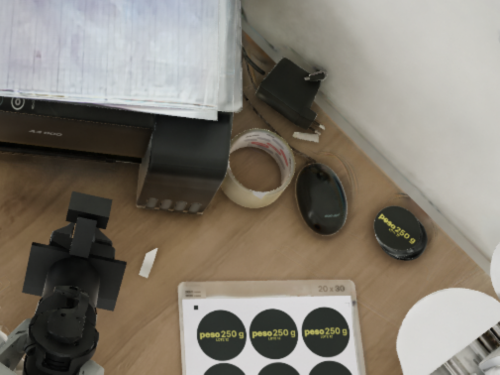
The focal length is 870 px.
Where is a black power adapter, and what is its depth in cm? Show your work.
Pixel: (280, 87)
Endpoints: (286, 119), (309, 72)
Size in the image = √((309 - 286)² + (119 - 72)²) = 52 px
Real size ≈ 6.9 cm
Distance from the camera = focal length × real size / size in the image = 870 × 6.9 / 52 = 115.4 cm
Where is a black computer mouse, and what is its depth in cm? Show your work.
Pixel: (321, 187)
Endpoints: (309, 163), (332, 234)
Size in the image = √((332 - 309)² + (234 - 163)²) = 75 px
Real size ≈ 9.5 cm
Distance from the camera = focal length × real size / size in the image = 870 × 9.5 / 75 = 110.2 cm
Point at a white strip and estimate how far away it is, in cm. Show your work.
Pixel: (150, 254)
Endpoints: (143, 276), (152, 250)
Size in the image = √((152 - 143)² + (276 - 250)²) = 28 px
Real size ≈ 3.4 cm
Distance from the camera = focal length × real size / size in the image = 870 × 3.4 / 28 = 105.6 cm
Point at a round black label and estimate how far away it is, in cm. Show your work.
Pixel: (389, 221)
Endpoints: (375, 217), (419, 238)
Size in the image = √((419 - 375)² + (238 - 217)²) = 49 px
Real size ≈ 6.0 cm
Distance from the camera = focal length × real size / size in the image = 870 × 6.0 / 49 = 106.5 cm
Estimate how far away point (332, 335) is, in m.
1.065
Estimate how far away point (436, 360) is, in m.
1.003
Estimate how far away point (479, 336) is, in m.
1.040
